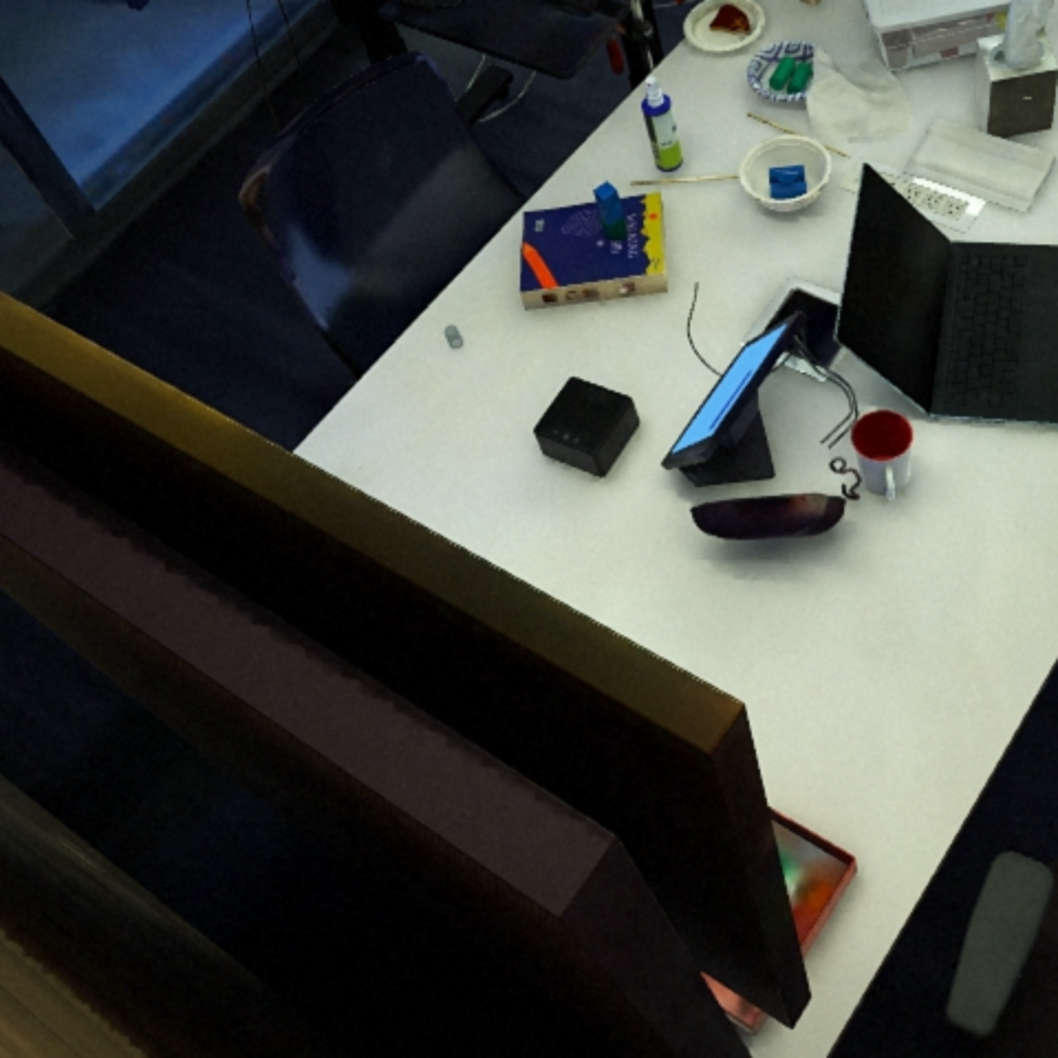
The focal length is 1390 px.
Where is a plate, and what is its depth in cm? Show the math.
Position in the image: (706, 9)
Edges: (683, 25), (764, 25)
Size in pixels = 764 - 683 = 81 px
Actual size ≈ 15.4 cm
Distance from the camera = focal length * actual size / size in pixels = 1390 * 15.4 / 81 = 264.3 cm
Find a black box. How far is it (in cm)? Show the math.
Position in the image: (578, 415)
Edges: (551, 402), (623, 449)
Size in pixels = sqrt((623 - 551)^2 + (449 - 402)^2) = 86 px
Actual size ≈ 13.1 cm
Distance from the camera = focal length * actual size / size in pixels = 1390 * 13.1 / 86 = 211.7 cm
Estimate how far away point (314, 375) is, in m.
3.318
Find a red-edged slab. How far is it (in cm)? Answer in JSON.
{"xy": [812, 937], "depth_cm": 170.8}
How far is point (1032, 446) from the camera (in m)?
2.046
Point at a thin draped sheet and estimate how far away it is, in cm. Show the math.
Position in the image: (851, 100)
Edges: (807, 93), (901, 86)
Size in pixels = sqrt((901 - 807)^2 + (93 - 86)^2) = 94 px
Actual size ≈ 17.2 cm
Distance from the camera = focal length * actual size / size in pixels = 1390 * 17.2 / 94 = 254.3 cm
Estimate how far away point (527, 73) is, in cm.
375.0
